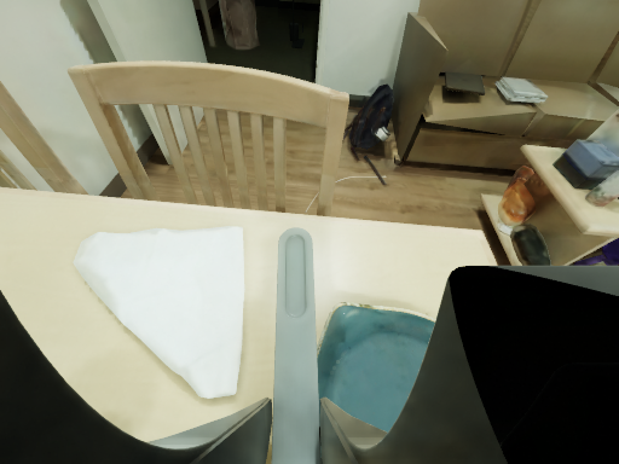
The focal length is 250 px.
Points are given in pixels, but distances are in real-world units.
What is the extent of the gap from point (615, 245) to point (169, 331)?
1.615 meters

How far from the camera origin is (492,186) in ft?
5.279

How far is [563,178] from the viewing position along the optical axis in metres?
0.995

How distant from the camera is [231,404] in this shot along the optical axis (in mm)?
226

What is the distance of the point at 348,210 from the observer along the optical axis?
1414 millimetres

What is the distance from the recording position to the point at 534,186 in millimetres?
1216

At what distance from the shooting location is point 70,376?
0.233 m

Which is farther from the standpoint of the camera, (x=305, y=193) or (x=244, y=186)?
(x=305, y=193)

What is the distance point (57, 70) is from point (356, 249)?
145.0 cm

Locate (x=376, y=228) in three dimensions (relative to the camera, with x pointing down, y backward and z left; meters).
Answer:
(-0.004, -0.360, -0.098)

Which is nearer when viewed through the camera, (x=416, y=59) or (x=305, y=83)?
(x=305, y=83)

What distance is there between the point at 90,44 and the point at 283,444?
67.63 inches

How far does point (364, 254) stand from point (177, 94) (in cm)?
43.5

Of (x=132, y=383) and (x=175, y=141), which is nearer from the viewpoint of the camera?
(x=132, y=383)

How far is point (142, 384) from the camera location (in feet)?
0.760

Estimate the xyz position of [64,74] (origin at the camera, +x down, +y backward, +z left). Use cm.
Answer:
(-66.2, -103.2, 102.7)

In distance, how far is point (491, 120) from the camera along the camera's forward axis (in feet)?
4.532
